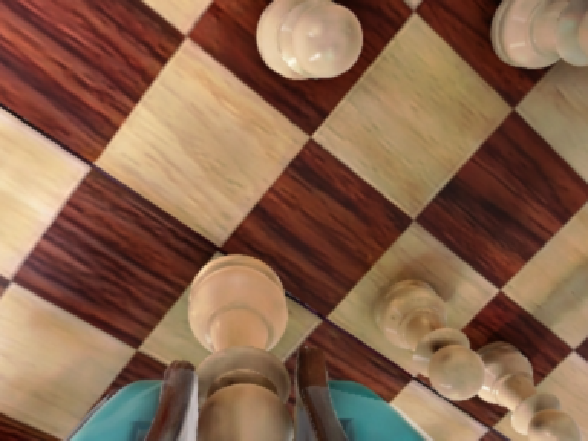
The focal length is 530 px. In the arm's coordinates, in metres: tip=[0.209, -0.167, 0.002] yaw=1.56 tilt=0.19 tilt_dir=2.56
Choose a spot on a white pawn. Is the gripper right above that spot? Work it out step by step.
White pawn: pixel (288, 25)
Where the gripper would land: (268, 239)
Offset right in the image: about 0.000 m
Offset up in the image: about 0.044 m
Image right, in the arm's axes = (cos(yaw), sin(yaw)) = (cos(1.56), sin(1.56)) = (0.011, 1.000)
Image up, in the arm's axes = (-sin(yaw), cos(yaw)) = (-1.000, 0.011)
Move = offset right * image right + offset up * image up = 0.000 * (0.011, 1.000) + 0.044 * (-1.000, 0.011) = (-0.044, 0.000) m
New position = tip + move = (0.209, -0.167) + (-0.044, 0.000) = (0.165, -0.167) m
Length of the move = sqrt((-0.044)^2 + 0.000^2) = 0.044 m
Lined up (within 0.02 m)? 0.044 >= 0.02, so no
